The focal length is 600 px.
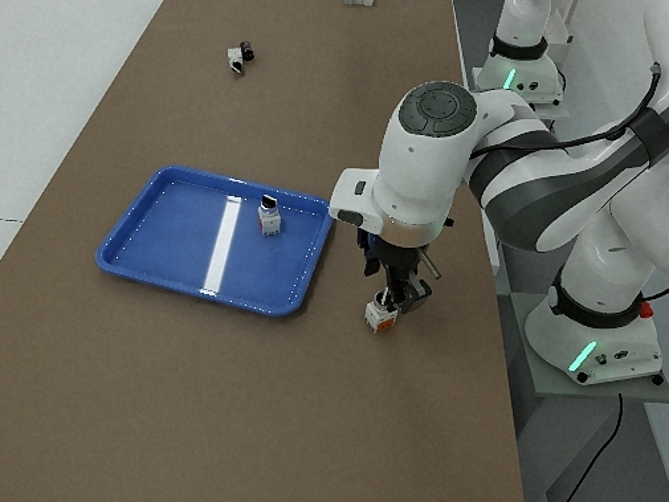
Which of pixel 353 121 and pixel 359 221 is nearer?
pixel 359 221

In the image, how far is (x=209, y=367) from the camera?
2.718ft

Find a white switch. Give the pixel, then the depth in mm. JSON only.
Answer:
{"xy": [270, 217], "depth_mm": 978}

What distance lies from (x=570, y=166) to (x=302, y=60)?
0.976 m

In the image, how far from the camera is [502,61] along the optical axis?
1.515 m

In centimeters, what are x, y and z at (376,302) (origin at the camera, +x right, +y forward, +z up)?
(6.0, 85.6, -7.3)

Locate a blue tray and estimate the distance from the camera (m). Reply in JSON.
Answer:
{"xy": [211, 248], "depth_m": 0.976}

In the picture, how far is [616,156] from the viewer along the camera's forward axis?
0.547 metres

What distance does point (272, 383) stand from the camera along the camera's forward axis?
2.690 feet

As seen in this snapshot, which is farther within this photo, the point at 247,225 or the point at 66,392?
the point at 247,225

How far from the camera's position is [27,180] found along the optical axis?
1.057 m

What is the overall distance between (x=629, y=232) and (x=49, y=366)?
2.600 ft

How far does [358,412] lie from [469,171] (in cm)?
36.5

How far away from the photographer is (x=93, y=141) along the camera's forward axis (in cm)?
114.6

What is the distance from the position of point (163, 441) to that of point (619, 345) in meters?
0.710

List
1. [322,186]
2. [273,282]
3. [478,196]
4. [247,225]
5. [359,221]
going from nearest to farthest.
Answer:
1. [478,196]
2. [359,221]
3. [273,282]
4. [247,225]
5. [322,186]

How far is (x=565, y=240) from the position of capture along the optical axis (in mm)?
584

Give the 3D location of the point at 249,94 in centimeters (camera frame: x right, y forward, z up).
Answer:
(-18.6, 129.5, 34.2)

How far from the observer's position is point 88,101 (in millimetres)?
1238
